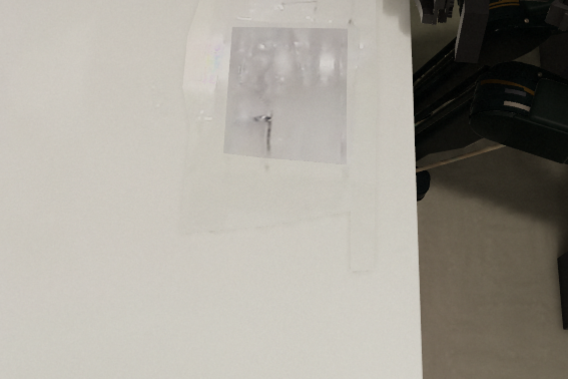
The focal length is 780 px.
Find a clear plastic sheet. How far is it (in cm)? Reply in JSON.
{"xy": [295, 152], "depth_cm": 93.5}
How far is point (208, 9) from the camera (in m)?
1.027
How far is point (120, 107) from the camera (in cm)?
97.8
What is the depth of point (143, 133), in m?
0.961
